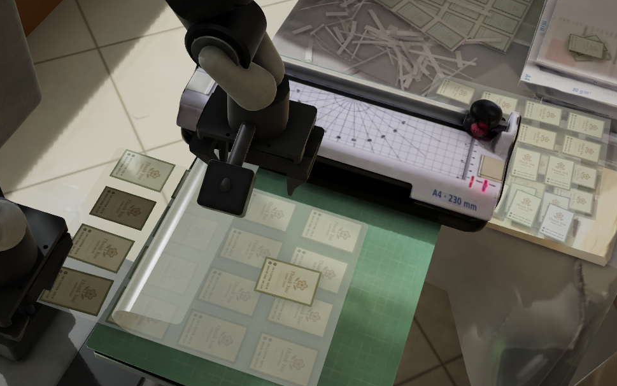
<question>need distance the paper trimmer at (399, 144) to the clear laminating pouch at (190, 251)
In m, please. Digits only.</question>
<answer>0.27</answer>
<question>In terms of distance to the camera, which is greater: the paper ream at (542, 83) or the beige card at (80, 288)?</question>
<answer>paper ream</answer>
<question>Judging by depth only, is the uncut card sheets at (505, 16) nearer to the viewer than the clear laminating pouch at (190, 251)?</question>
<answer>No</answer>
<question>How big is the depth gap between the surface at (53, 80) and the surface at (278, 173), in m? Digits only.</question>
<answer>1.34</answer>
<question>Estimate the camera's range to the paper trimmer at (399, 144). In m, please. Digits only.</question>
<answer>0.86</answer>
